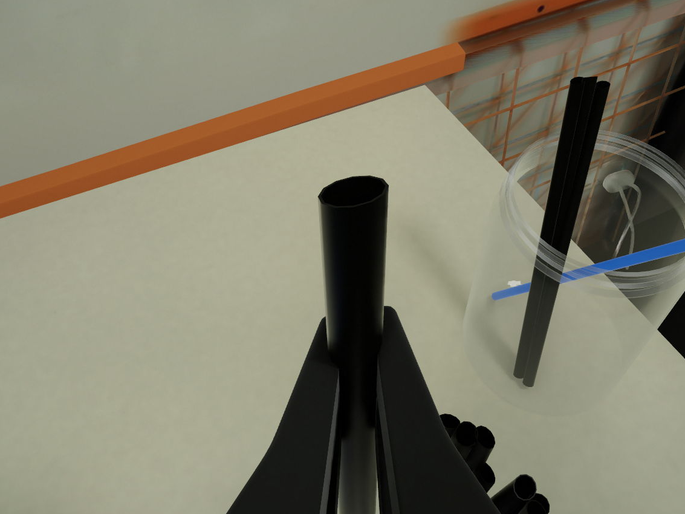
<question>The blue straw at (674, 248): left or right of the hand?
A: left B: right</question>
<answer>B</answer>
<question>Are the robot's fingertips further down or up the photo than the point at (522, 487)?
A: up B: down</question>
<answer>A</answer>
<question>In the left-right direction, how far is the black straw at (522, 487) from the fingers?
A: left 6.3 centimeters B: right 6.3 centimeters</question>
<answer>B</answer>
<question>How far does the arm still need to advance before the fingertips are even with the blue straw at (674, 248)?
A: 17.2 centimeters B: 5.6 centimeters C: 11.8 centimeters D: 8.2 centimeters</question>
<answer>A</answer>
